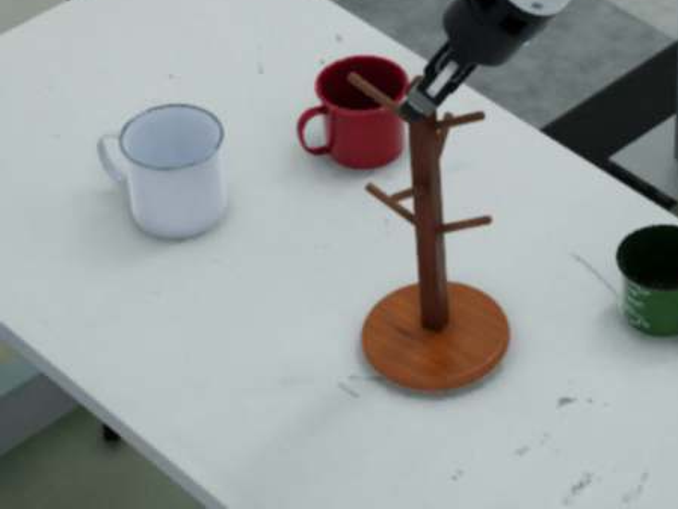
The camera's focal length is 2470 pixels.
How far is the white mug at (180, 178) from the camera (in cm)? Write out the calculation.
Physical span ~ 14.0 cm
Opposite edges: (143, 111), (207, 227)
Span in pixels = sqrt((207 - 143)**2 + (227 - 111)**2) = 132 px
Depth = focal length * physical span / span in pixels = 2470 * 14.0 / 132 = 262.0 cm
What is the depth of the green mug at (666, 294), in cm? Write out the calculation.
Physical span ~ 11.5 cm
Opposite edges: (663, 225), (669, 338)
Span in pixels = sqrt((669 - 663)**2 + (338 - 225)**2) = 113 px
Depth = focal length * physical span / span in pixels = 2470 * 11.5 / 113 = 251.4 cm
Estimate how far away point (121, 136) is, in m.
2.564
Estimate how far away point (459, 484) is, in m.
2.321
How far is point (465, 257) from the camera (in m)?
2.571
